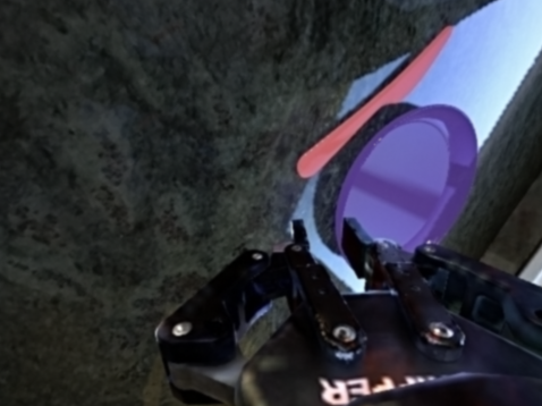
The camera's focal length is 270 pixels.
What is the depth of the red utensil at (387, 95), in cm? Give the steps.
Physical size ≈ 16.6 cm
Edge pixels: (299, 175), (444, 45)
Size in the image = √((444 - 299)² + (175 - 45)²) = 195 px
Distance from the camera = focal length × physical size / size in the image = 270 × 16.6 / 195 = 23.0 cm
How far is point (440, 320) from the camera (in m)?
0.074
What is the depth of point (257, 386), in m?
0.065
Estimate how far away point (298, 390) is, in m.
0.064
